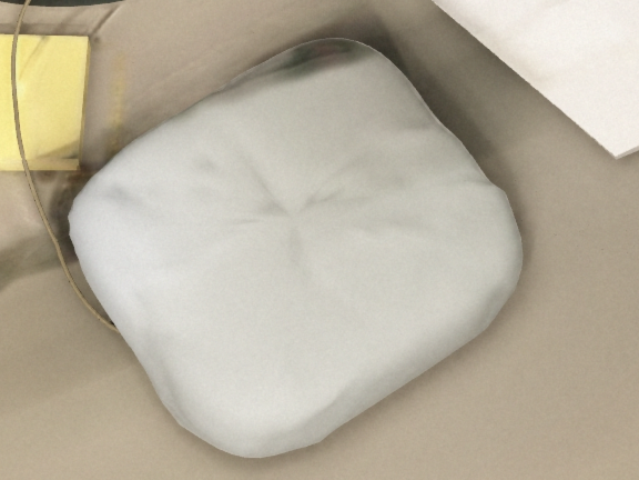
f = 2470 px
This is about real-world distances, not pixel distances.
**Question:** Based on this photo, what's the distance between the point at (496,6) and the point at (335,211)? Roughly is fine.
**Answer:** About 0.2m apart.

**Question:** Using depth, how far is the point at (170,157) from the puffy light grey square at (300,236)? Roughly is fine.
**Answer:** Best guess: 0.1m.

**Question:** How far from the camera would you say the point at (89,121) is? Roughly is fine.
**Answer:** I'd estimate 1.8m.

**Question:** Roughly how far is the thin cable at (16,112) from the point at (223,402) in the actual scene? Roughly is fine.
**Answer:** Around 0.3m.

